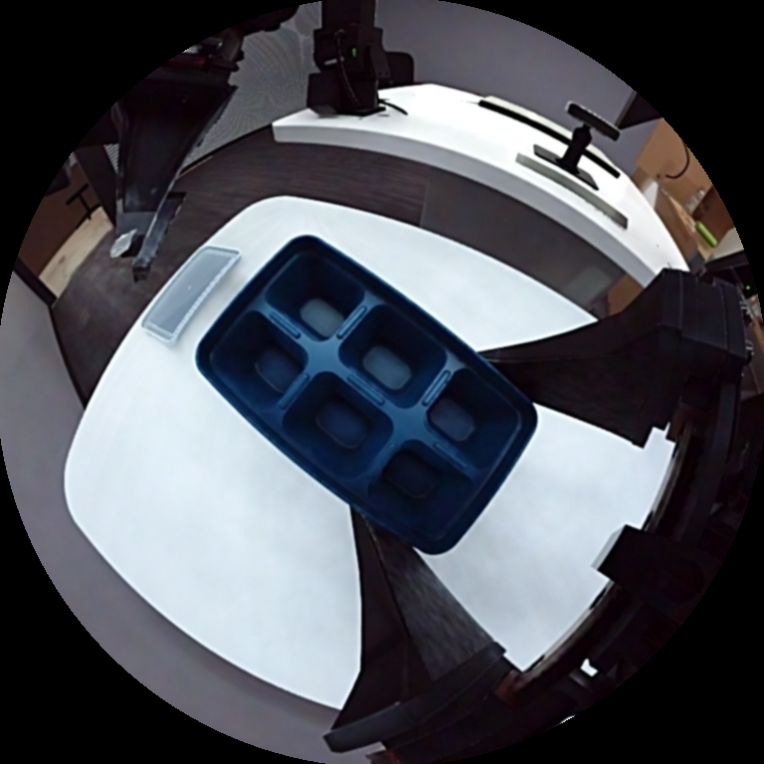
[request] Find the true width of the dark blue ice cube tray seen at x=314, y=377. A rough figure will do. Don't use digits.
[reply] Six centimetres
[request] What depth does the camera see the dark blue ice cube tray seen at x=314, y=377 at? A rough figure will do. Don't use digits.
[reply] Nine centimetres
